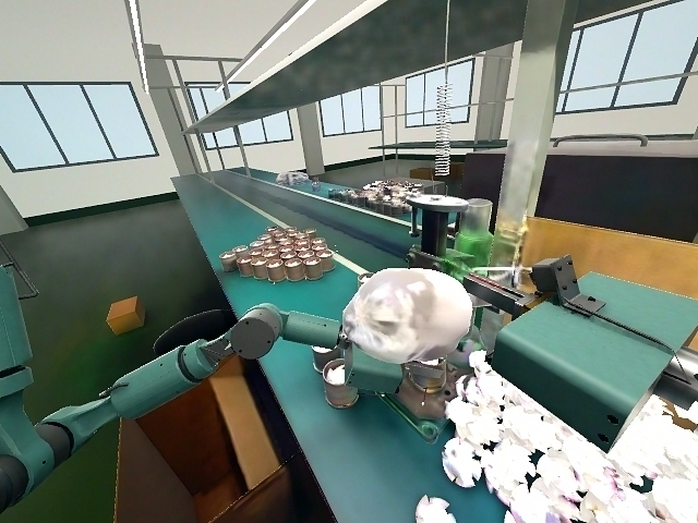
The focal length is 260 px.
If I'm looking through this camera, how far away is the surface at (172, 509)? (in cm) Reply in plain English. Answer: The distance between the lens and the surface at (172, 509) is 77.6 cm.
For this photo, is the surface at (464, 314) or the surface at (586, 208) closer to the camera? Reply in plain English. Answer: Of the surface at (464, 314) and the surface at (586, 208), nearest the camera position is the surface at (464, 314).
camera to the surface at (76, 467) distance pls
(in cm) Reply in plain English. Answer: The z-distance from the camera to the surface at (76, 467) is 112.8 cm.
The surface at (549, 467) or the surface at (259, 379), farther from camera? Reply in plain English. Answer: Between the surface at (259, 379) and the surface at (549, 467), the one that lies farther from the camera is the surface at (259, 379).
Tell me if the surface at (645, 161) is beyond 26 cm from the camera. Answer: Yep.
